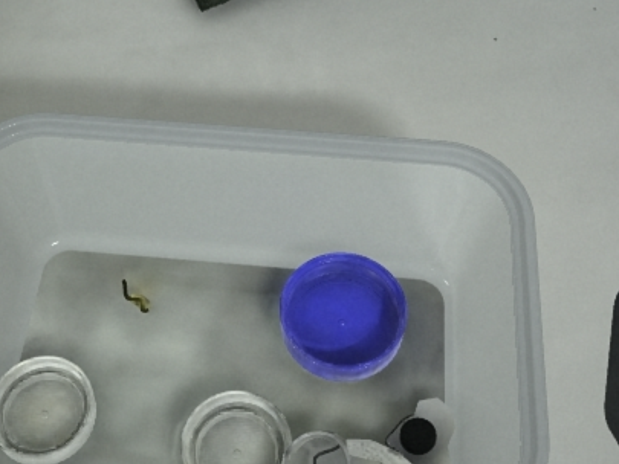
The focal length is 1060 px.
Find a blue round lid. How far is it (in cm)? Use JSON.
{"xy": [367, 307], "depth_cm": 34.4}
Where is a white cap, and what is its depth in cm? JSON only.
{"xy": [51, 394], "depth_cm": 32.9}
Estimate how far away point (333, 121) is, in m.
0.40
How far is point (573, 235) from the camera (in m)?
0.36
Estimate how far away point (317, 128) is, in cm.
39.4
